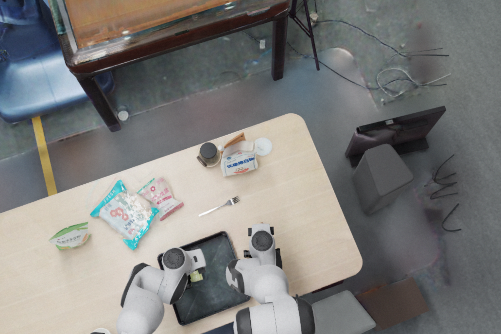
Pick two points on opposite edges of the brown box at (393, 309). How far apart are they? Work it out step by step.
Physical size ≈ 17.6 cm
Endpoints: (384, 285), (399, 322)
Size in pixels = sqrt((399 - 384)^2 + (322 - 285)^2) = 40 px
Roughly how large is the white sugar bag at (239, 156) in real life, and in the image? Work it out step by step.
Physical size ≈ 13.5 cm
Endpoints: (221, 160), (255, 154)
Size in pixels = sqrt((255 - 221)^2 + (160 - 154)^2) = 35 px
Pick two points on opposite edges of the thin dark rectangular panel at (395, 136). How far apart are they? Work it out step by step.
Physical size ≈ 44.4 cm
Endpoints: (346, 149), (432, 127)
Size in pixels = sqrt((432 - 346)^2 + (149 - 127)^2) = 89 px
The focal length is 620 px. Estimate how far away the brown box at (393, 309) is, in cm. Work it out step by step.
Distance = focal length * physical size / size in pixels = 620 * 17.6 / 40 = 272.8 cm
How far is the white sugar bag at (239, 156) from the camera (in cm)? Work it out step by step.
Distance = focal length * physical size / size in pixels = 620 * 13.5 / 35 = 239.1 cm
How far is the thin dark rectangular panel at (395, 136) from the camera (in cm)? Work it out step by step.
Distance = focal length * physical size / size in pixels = 620 * 44.4 / 89 = 309.3 cm
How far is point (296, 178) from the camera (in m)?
2.439
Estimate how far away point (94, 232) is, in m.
2.376
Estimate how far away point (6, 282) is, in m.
2.321
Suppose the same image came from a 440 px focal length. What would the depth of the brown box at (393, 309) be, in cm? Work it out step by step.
Distance = focal length * physical size / size in pixels = 440 * 17.6 / 40 = 193.6 cm
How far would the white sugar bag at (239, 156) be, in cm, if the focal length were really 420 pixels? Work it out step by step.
Distance = focal length * physical size / size in pixels = 420 * 13.5 / 35 = 162.0 cm
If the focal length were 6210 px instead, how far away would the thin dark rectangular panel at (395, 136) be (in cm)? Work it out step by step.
Distance = focal length * physical size / size in pixels = 6210 * 44.4 / 89 = 3098.0 cm
